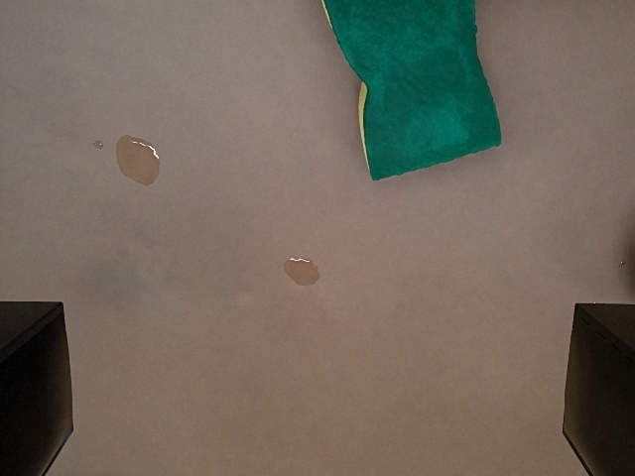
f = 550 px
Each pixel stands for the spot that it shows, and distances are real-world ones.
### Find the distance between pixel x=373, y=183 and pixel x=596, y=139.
About 0.128 metres, straight-line.

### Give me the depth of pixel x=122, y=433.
0.412 metres from the camera.

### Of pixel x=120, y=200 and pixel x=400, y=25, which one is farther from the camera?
Pixel x=120, y=200 is more distant.

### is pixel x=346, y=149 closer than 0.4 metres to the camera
Yes.

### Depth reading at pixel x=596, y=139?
Roughly 0.313 metres from the viewpoint.

